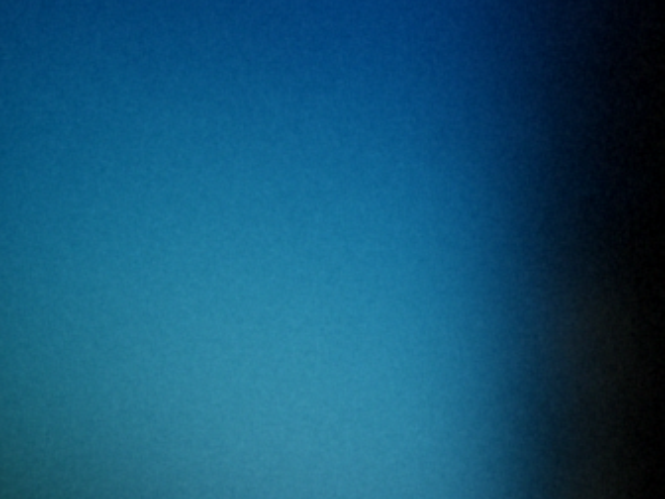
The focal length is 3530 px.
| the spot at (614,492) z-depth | 4.04 m. |
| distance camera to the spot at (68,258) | 4.32 m. |
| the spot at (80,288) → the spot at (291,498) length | 0.37 m. |
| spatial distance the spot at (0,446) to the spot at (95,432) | 0.16 m. |
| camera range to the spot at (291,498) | 4.28 m. |
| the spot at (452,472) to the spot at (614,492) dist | 0.21 m. |
